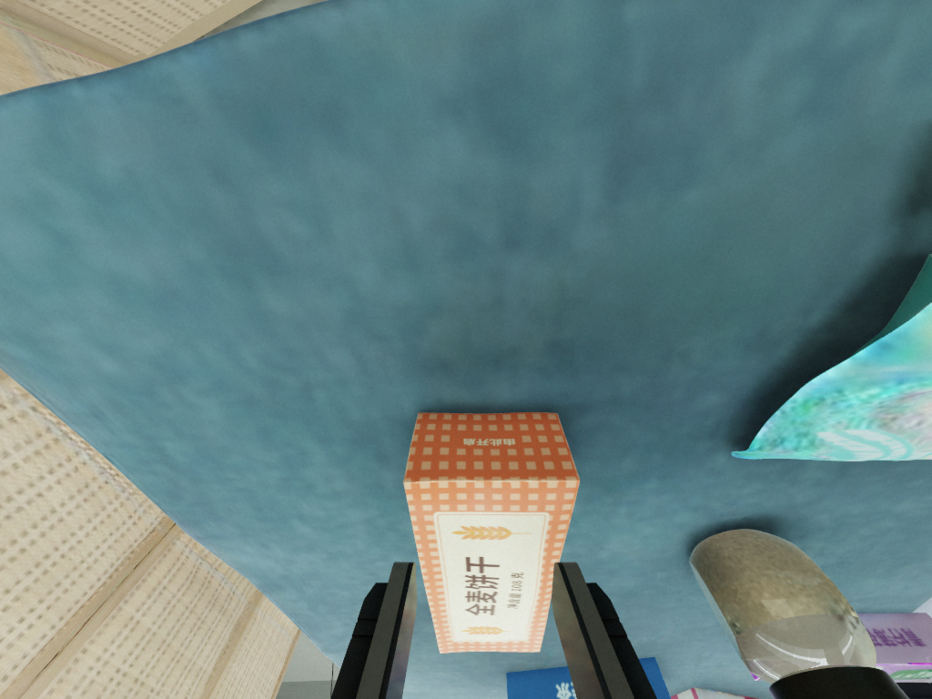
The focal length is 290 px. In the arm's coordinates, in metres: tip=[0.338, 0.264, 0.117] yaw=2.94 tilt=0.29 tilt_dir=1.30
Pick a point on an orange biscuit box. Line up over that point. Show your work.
Orange biscuit box: pixel (491, 554)
Spot straight below the gripper: (479, 402)
Offset right in the picture ≈ 0.008 m
Offset up in the picture ≈ -0.073 m
Picture right, in the arm's axes = (cos(yaw), sin(yaw)) = (cos(2.94), sin(2.94)) = (-0.980, 0.200)
Picture up, in the arm's axes = (-sin(yaw), cos(yaw)) = (-0.200, -0.980)
Move = offset right × picture right + offset up × picture up = 0.008 × (-0.980, 0.200) + (-0.073) × (-0.200, -0.980) = (0.007, 0.073) m
Goal = tip + move = (0.338, 0.264) + (0.007, 0.073) = (0.345, 0.337) m
Length of the move = √(0.007² + 0.073²) = 0.073 m
Already lined up (within 0.02 m)? 0.073 ≥ 0.02, so no
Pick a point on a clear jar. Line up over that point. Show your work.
Clear jar: pixel (766, 615)
Spot straight below the gripper: (479, 402)
Offset right in the picture ≈ 0.193 m
Offset up in the picture ≈ -0.130 m
Picture right, in the arm's axes = (cos(yaw), sin(yaw)) = (cos(2.94), sin(2.94)) = (-0.980, 0.200)
Picture up, in the arm's axes = (-sin(yaw), cos(yaw)) = (-0.200, -0.980)
Move = offset right × picture right + offset up × picture up = 0.193 × (-0.980, 0.200) + (-0.130) × (-0.200, -0.980) = (-0.163, 0.166) m
Goal = tip + move = (0.338, 0.264) + (-0.163, 0.166) = (0.175, 0.430) m
Length of the move = √((-0.163)² + 0.166²) = 0.233 m
Already lined up (within 0.02 m)? 0.233 ≥ 0.02, so no
